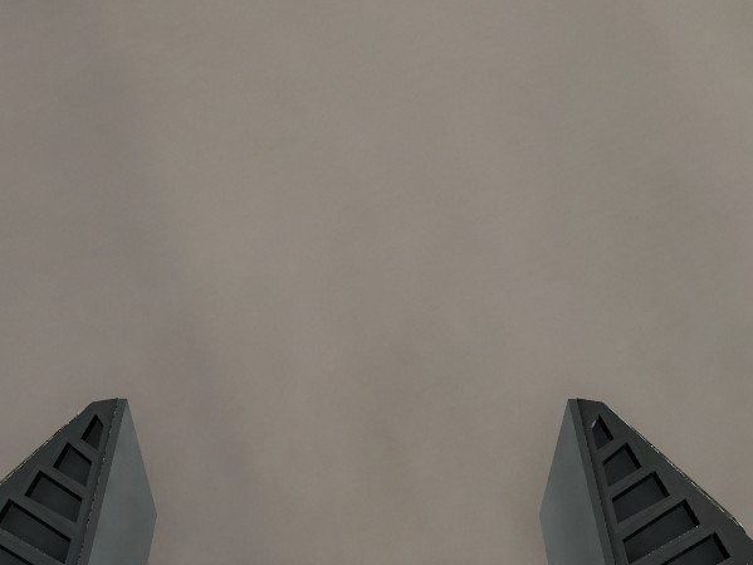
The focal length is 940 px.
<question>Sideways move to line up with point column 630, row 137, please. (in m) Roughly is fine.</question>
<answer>0.06 m right.</answer>
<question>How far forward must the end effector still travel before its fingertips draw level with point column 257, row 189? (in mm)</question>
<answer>84 mm.</answer>
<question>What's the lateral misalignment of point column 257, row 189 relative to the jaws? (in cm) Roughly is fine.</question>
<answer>2 cm left.</answer>
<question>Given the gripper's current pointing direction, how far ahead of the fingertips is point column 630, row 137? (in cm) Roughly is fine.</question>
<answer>9 cm.</answer>
